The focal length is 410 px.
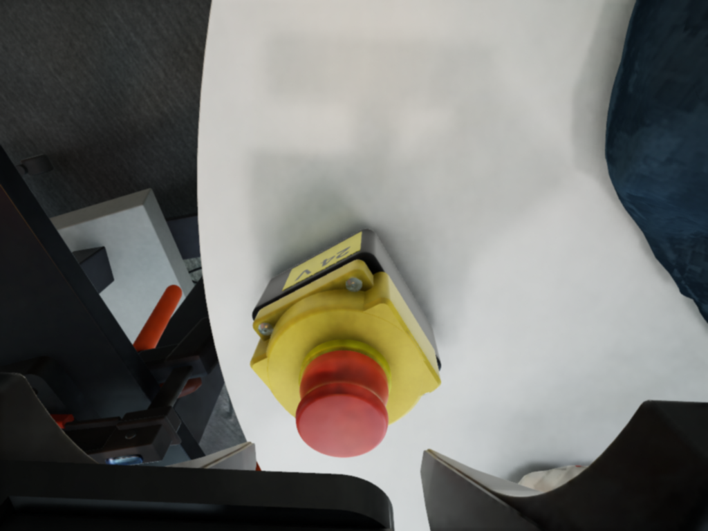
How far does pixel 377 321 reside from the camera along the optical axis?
171 mm

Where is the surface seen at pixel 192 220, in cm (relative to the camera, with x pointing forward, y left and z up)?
(99.2, 39.2, 11.0)

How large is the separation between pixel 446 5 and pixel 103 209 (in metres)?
0.968

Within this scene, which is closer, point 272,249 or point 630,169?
point 630,169

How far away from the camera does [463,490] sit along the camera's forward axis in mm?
100

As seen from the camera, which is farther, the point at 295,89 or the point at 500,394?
the point at 500,394

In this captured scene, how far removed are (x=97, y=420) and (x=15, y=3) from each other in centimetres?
110.5

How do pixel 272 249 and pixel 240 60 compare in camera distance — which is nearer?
pixel 240 60

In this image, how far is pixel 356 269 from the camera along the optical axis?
0.176m

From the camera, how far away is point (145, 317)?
1006mm

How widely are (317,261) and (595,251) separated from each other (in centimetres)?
14.9

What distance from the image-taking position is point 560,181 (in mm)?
203

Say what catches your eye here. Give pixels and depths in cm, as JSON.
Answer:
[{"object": "emergency stop button", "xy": [320, 352], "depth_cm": 17.2}]

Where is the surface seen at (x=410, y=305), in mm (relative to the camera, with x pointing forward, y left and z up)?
(210, -29, -20)

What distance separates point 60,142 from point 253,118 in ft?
3.645

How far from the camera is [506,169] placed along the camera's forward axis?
0.661ft

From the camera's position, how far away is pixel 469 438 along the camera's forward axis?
282 mm

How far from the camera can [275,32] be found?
0.179 metres
